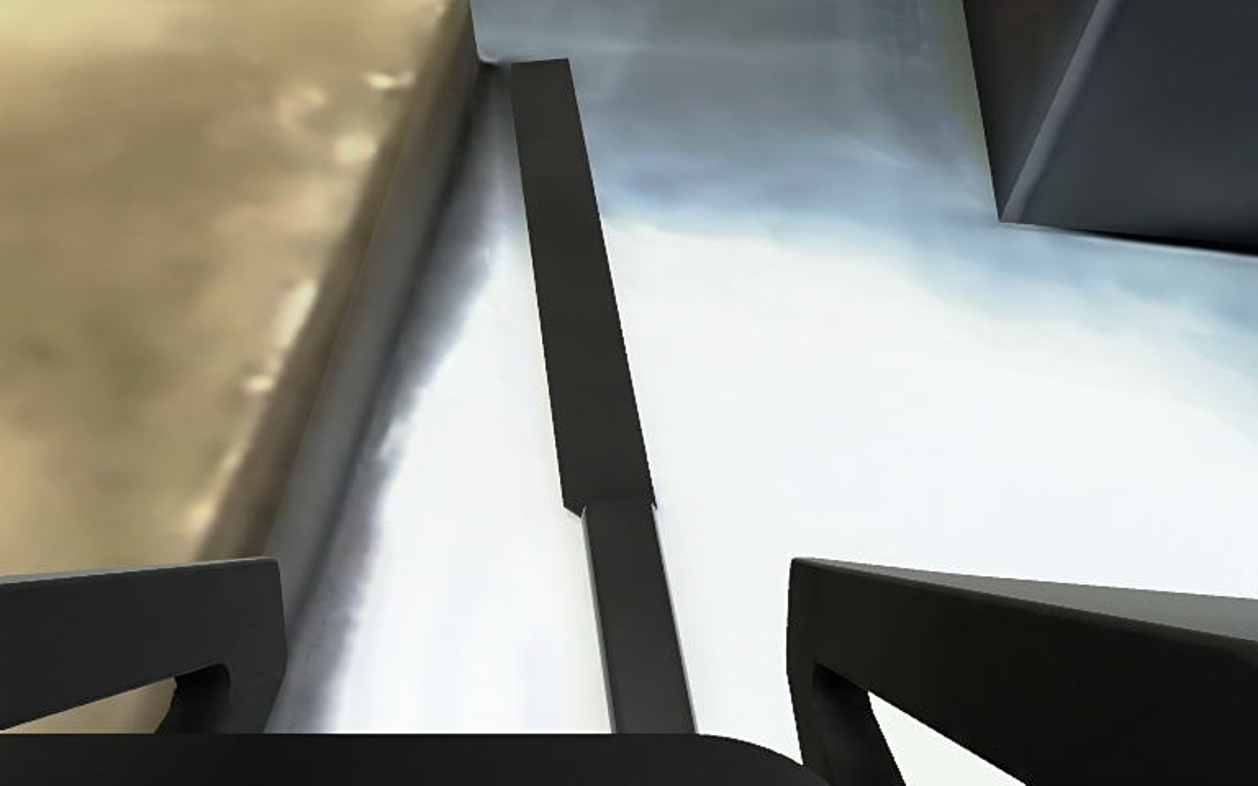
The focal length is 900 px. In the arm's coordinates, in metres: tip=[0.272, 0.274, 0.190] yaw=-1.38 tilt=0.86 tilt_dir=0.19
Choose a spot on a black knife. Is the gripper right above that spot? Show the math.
Black knife: at (618, 582)
Where the gripper would land: below the picture
Gap right in the picture ≈ 0.009 m
Gap up in the picture ≈ 0.046 m
Picture right, in the arm's axes = (cos(yaw), sin(yaw)) = (cos(-1.38), sin(-1.38)) = (0.190, -0.982)
Picture up, in the arm's axes = (-sin(yaw), cos(yaw)) = (0.982, 0.190)
Move = gap right × picture right + gap up × picture up = 0.009 × (0.190, -0.982) + 0.046 × (0.982, 0.190) = (0.047, 0.000) m
New position = tip + move = (0.272, 0.274) + (0.047, 0.000) = (0.319, 0.274) m
Length of the move = √(0.047² + 0.000²) = 0.047 m
Lined up (within 0.02 m)? 0.047 ≥ 0.02, so no
